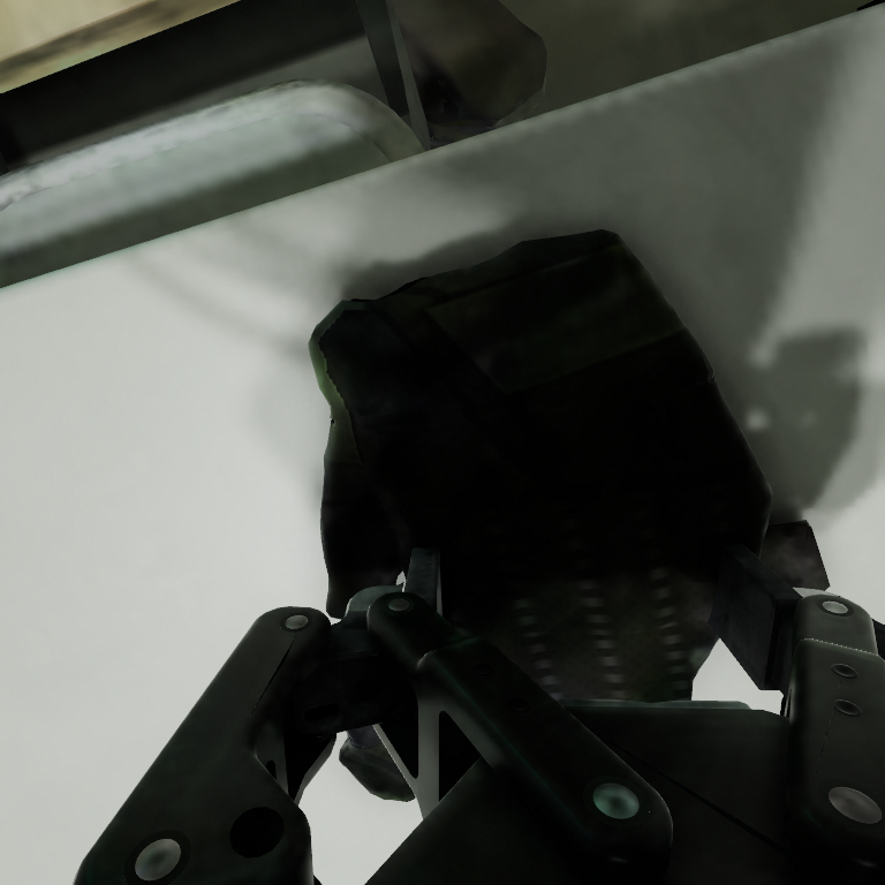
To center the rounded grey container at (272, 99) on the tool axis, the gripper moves 15cm left and 19cm up.
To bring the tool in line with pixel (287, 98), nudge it left.
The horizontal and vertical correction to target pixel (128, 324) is 12cm left and 6cm up.
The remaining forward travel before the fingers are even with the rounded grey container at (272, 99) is 28cm.
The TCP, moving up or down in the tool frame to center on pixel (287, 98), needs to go 19cm up.
